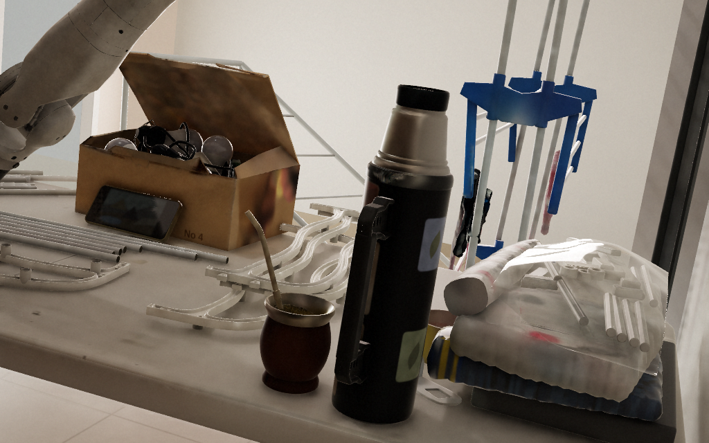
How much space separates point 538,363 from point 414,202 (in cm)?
21.3

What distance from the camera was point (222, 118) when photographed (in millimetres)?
1685

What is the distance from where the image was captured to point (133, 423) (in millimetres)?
2381

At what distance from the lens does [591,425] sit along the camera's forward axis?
0.973m

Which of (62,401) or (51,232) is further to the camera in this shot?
(62,401)

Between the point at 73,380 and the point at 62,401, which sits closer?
the point at 73,380

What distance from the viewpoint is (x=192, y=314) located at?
1.135m

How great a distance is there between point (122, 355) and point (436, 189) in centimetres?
41.7

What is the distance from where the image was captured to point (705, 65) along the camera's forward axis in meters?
2.101

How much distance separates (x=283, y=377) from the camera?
979 mm

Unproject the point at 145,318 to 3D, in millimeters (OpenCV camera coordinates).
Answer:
(-270, 125, 1152)

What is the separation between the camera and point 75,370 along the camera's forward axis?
1012 millimetres

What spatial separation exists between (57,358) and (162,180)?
58.3 centimetres

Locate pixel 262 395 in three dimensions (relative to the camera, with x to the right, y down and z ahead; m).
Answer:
(-0.100, 0.189, 0.971)

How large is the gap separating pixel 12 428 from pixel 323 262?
1186mm

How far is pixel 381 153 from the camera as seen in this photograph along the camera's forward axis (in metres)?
0.910

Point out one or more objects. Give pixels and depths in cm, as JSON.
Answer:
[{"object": "clear bag", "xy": [566, 289], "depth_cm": 98.0}, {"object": "white side support", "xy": [92, 275], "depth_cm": 127.1}, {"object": "thermos", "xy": [408, 209], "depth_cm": 89.0}, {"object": "brown mate cup", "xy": [302, 327], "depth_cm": 96.3}, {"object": "black smartphone", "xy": [129, 212], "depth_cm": 155.1}]

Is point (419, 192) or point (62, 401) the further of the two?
point (62, 401)
